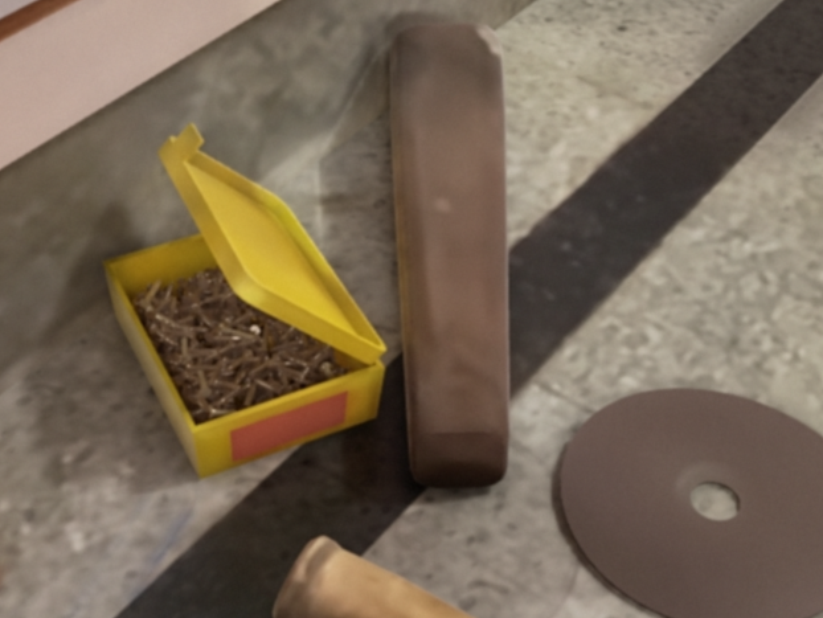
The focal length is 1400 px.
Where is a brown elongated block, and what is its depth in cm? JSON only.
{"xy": [449, 373], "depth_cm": 55.0}
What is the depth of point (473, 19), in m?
0.789
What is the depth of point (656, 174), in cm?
72.2
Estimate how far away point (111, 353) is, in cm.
60.7
